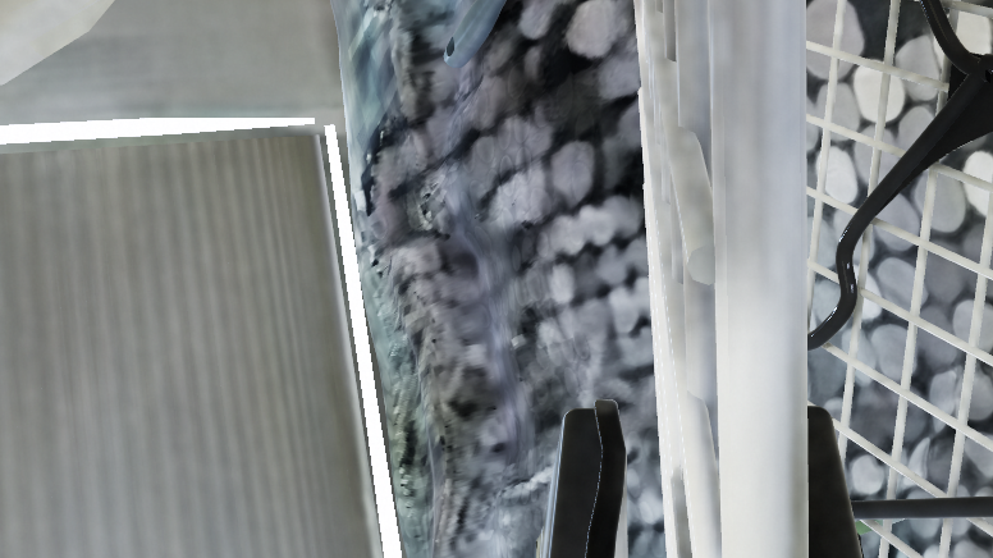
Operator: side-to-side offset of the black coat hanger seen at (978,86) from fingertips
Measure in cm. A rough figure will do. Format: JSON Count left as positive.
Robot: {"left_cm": -10}
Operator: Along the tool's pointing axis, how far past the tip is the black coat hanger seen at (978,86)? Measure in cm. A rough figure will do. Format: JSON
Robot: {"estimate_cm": 24}
